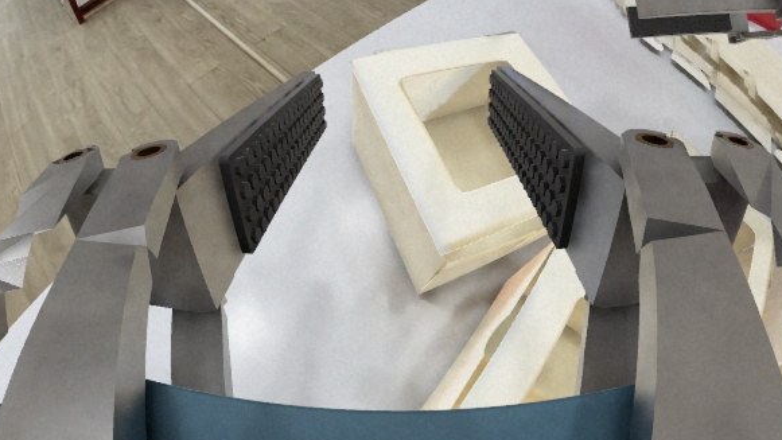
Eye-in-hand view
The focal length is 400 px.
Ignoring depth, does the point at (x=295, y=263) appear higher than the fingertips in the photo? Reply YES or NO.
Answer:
NO.
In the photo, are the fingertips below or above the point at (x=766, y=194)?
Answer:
Above.
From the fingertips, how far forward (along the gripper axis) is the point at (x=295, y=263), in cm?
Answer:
7.4
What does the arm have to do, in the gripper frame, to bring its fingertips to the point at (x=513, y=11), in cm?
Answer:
12.4 right, then 2.3 up, then 34.8 forward
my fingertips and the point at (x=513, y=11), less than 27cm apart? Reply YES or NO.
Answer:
NO.
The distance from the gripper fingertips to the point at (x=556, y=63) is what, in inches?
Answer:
12.8
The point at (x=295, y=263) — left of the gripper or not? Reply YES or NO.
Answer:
YES.
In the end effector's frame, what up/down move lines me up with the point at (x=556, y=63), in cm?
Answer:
2.9 down
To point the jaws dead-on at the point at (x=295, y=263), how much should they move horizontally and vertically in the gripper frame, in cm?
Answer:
7.7 left, then 13.1 down
